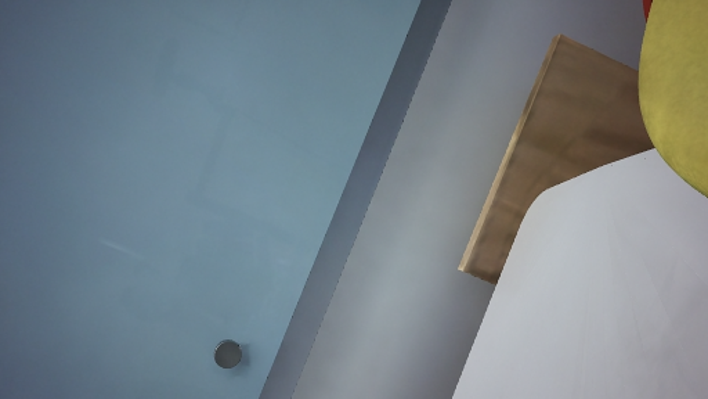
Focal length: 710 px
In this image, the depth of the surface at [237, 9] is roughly 646 millimeters.
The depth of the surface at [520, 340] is 550 millimeters.
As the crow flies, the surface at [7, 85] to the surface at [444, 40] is 405 millimeters.
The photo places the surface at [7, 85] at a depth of 610 millimeters.
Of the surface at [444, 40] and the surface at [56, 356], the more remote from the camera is the surface at [444, 40].
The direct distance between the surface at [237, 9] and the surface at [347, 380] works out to 362 millimeters.
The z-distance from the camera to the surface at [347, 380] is 681 millimeters.
